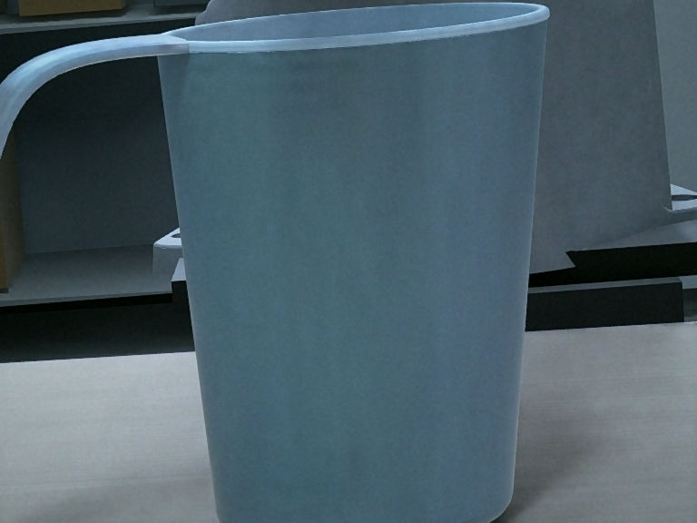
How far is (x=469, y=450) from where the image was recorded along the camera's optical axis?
51.0cm

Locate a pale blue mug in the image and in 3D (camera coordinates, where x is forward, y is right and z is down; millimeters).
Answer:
(391, 372), at (500, 8, 21)

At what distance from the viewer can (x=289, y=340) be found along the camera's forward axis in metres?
0.50

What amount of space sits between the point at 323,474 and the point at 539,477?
73mm

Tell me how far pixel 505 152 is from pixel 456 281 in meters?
0.03

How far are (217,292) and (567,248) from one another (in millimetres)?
306

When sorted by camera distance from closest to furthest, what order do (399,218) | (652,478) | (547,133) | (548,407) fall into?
1. (399,218)
2. (652,478)
3. (548,407)
4. (547,133)

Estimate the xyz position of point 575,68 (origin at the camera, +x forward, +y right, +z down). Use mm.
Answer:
(811, 71, -60)

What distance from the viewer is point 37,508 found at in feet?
1.86

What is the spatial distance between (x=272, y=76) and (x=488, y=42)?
4.2cm

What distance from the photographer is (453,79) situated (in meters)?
0.49

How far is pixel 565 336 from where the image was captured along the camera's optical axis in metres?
0.71

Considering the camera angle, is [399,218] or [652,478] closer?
[399,218]

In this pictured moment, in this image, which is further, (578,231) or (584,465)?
(578,231)

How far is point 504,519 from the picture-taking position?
0.53 m

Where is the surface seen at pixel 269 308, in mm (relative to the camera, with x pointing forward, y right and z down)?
(501, -15, 9)

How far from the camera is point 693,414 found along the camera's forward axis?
60.8 centimetres

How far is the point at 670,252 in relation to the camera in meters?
0.80
